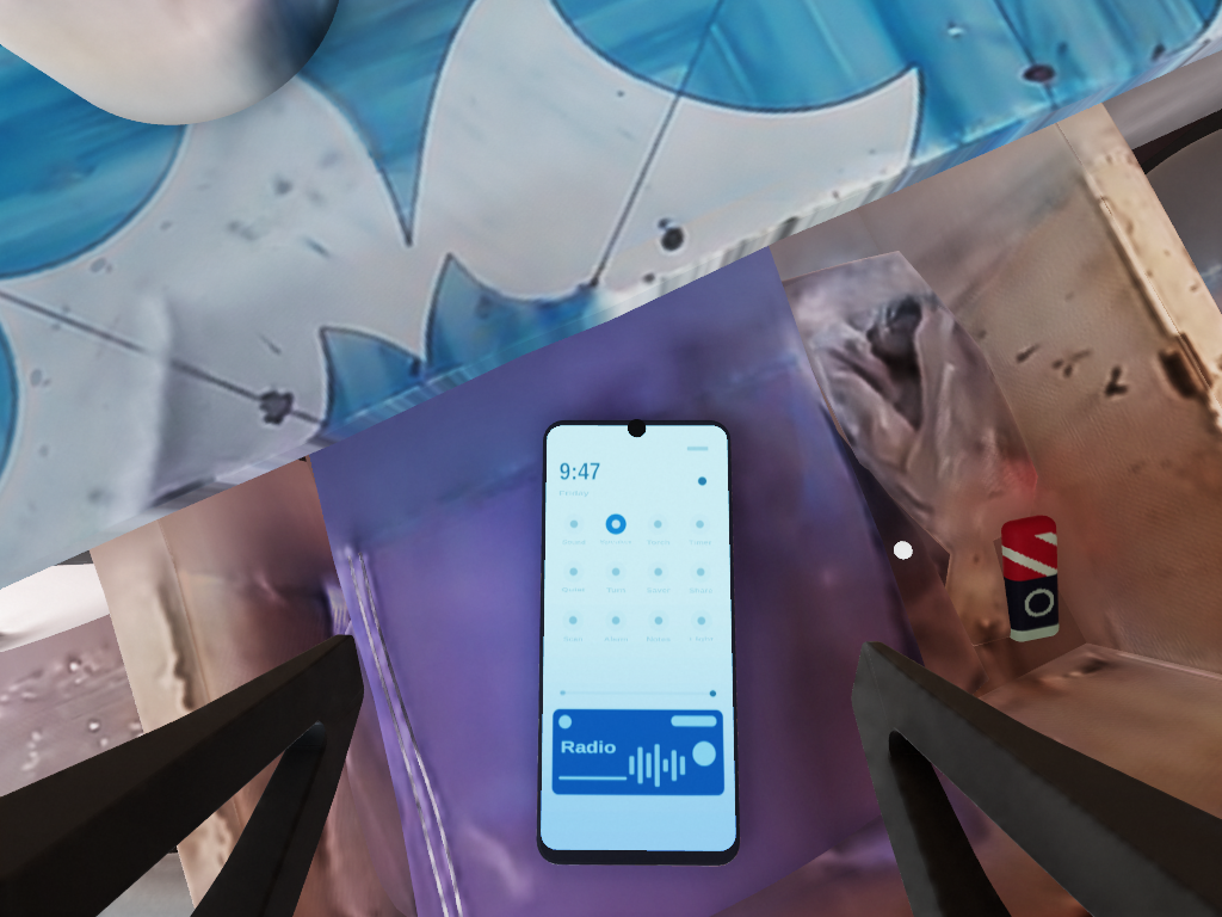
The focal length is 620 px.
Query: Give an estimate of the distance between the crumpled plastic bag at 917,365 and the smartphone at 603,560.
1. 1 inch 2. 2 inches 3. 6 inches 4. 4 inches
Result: 3. 6 inches
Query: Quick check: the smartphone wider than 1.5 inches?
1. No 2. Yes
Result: 2. Yes
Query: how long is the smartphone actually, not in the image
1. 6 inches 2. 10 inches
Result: 1. 6 inches
